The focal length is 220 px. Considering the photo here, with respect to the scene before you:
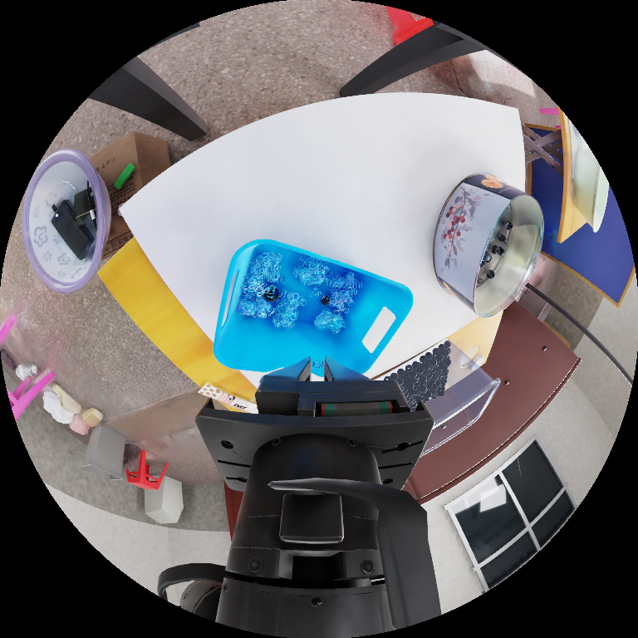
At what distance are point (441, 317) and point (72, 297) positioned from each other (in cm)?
119.5

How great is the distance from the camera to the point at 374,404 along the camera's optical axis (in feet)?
0.276

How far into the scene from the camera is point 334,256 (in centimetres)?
21.3

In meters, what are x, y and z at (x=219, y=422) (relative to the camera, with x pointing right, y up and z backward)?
(-0.039, -0.041, -0.075)

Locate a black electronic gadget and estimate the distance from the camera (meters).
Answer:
(85, 238), 0.274 meters

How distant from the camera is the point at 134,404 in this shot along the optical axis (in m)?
0.872

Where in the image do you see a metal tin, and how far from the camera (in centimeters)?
(475,213), 16.7 centimeters

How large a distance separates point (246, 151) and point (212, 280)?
122 millimetres

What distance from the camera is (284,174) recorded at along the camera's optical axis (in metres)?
0.155

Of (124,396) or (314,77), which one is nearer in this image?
(314,77)

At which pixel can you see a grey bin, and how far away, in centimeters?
[108,439], 83.8 centimeters

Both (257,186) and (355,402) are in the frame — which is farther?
(257,186)

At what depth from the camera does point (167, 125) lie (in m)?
0.235

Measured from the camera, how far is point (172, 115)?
0.208 metres

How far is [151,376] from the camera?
0.815 meters

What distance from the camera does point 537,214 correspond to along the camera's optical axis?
0.576ft

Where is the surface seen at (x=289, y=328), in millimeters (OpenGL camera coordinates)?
(-30, -10, -223)

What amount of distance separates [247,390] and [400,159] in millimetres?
350

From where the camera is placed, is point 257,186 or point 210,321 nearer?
point 257,186

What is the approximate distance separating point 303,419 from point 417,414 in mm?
46
